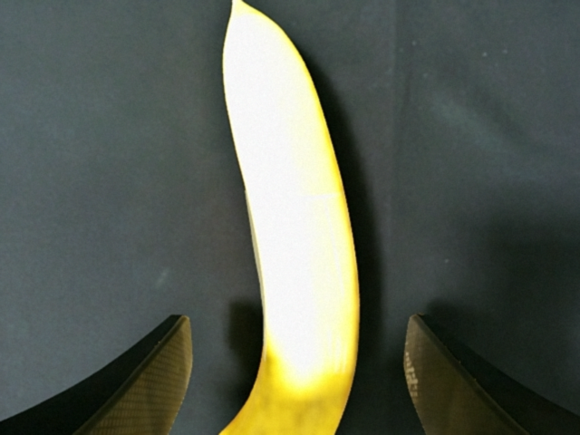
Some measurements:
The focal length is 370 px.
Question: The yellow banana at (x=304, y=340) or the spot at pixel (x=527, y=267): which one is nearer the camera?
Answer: The yellow banana at (x=304, y=340).

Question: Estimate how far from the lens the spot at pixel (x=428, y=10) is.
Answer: 13.0cm.

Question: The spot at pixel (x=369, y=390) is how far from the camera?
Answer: 15.2cm.

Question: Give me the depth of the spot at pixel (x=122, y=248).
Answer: 14.5cm.

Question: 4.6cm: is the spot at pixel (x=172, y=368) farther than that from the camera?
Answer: Yes.

